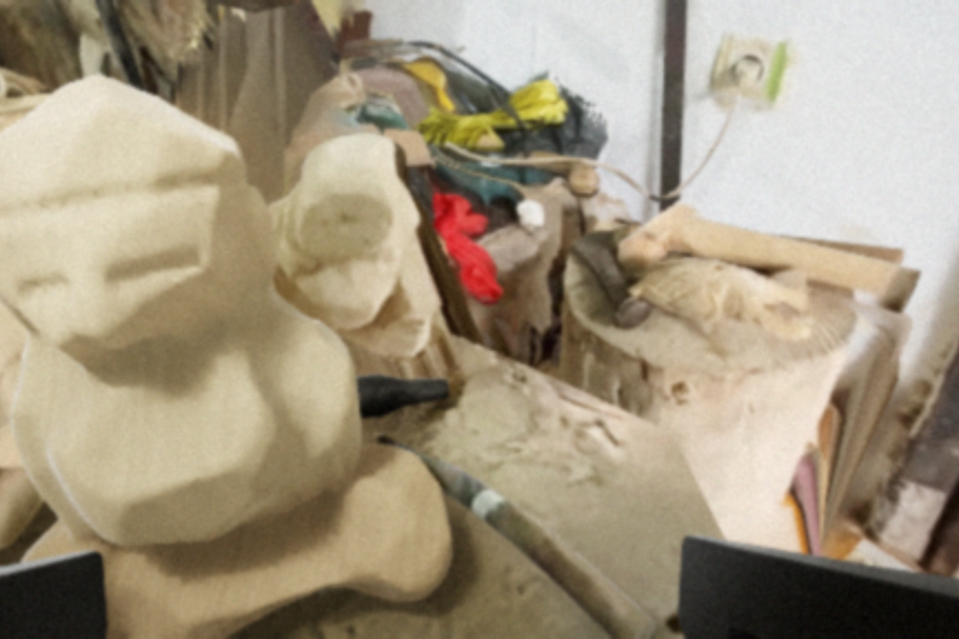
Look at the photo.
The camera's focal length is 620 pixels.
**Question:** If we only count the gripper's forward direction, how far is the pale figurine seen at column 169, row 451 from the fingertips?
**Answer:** 6.9 centimeters

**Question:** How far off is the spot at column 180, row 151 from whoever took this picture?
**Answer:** 15.0 centimeters

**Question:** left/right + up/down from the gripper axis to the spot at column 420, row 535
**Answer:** 0.6 centimeters to the right; 4.5 centimeters down

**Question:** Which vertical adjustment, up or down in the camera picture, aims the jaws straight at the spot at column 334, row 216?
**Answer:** Up

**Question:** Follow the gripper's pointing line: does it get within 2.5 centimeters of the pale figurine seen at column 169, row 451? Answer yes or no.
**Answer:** No

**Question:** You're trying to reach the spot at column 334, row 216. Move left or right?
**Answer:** Left

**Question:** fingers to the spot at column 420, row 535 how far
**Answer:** 11.4 centimeters

